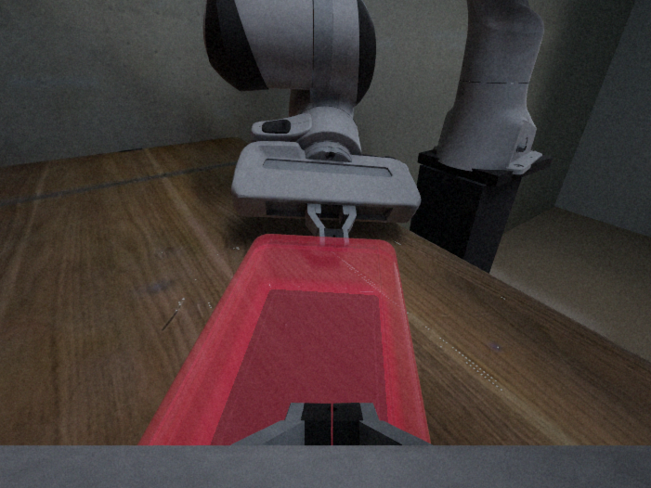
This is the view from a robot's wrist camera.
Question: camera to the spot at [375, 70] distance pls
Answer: About 96.8cm

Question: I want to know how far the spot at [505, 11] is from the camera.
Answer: About 44.1cm

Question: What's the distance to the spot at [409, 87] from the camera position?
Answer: About 107.6cm

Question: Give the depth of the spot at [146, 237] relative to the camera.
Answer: About 37.0cm

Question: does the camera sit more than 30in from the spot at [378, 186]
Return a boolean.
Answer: False

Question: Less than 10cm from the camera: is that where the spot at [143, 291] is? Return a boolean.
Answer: False

